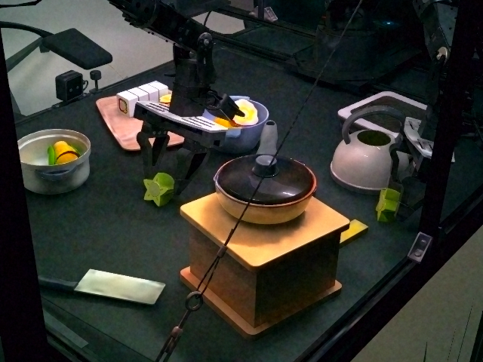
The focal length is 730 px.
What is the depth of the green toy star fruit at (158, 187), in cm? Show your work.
Real size: about 5.0 cm
Opposite edges: (158, 172), (158, 206)
Size in the image = 206 - 172 = 34 px
Depth = focal length * real size / size in the image = 730 * 5.0 / 34 = 107.4 cm
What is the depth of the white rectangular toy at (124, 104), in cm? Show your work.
Real size: about 4.3 cm
Opposite edges: (122, 114), (128, 92)
Size in the image = sqrt((128 - 122)^2 + (114 - 92)^2) = 23 px
Depth = focal length * real size / size in the image = 730 * 4.3 / 23 = 136.5 cm
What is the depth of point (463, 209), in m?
1.071
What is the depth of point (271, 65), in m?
1.568
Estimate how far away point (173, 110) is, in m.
1.053
